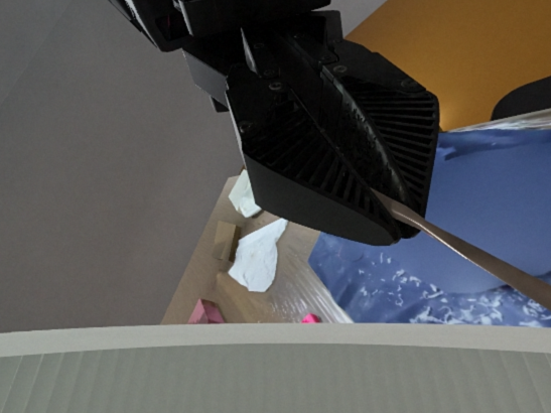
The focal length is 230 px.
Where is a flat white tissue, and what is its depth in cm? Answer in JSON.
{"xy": [259, 268], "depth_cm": 51.2}
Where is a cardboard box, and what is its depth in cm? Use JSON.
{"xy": [225, 249], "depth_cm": 68.3}
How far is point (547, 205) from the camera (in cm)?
18.6
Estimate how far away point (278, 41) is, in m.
0.12
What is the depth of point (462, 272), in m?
0.21
